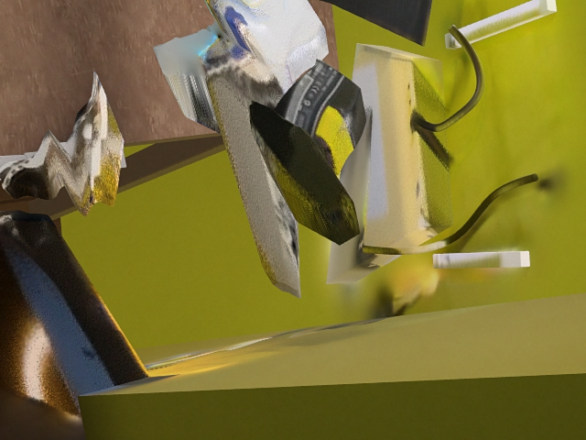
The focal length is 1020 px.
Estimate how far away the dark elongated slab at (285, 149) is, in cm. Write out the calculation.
Real size ≈ 15.2 cm
Edge pixels: (253, 100), (345, 242)
Size in pixels = √((345 - 253)² + (242 - 100)²) = 169 px
Distance from the camera = focal length · real size / size in pixels = 1020 · 15.2 / 169 = 91.7 cm
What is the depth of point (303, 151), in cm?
87.1
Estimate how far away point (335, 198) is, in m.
0.884
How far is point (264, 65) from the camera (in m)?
0.888
